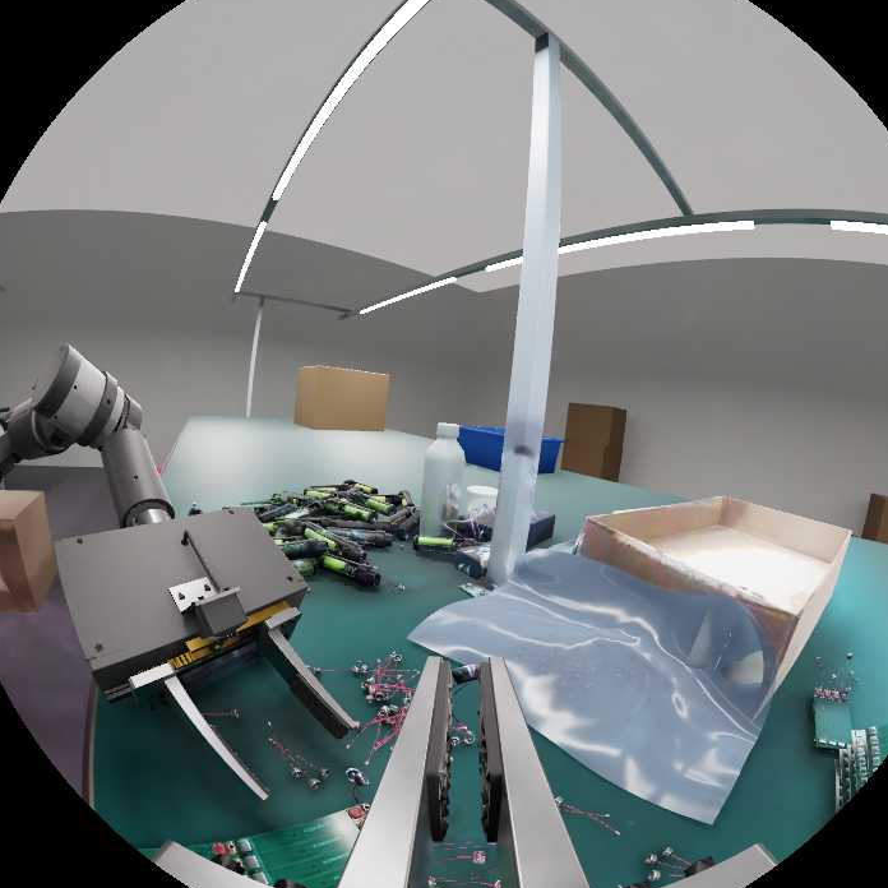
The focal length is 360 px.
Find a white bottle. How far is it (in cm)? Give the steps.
Location: (448, 465)
Edge pixels: (422, 478), (462, 482)
Span in the image = √((462 - 422)² + (482 - 478)²) = 40 px
Real span ≈ 6.4 cm
Distance = focal length · real span / span in the image = 360 · 6.4 / 40 = 57.6 cm
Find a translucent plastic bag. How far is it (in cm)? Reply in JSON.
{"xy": [587, 658], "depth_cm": 25.8}
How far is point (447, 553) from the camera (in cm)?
51.5
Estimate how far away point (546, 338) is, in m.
0.412
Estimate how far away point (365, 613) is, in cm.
34.7
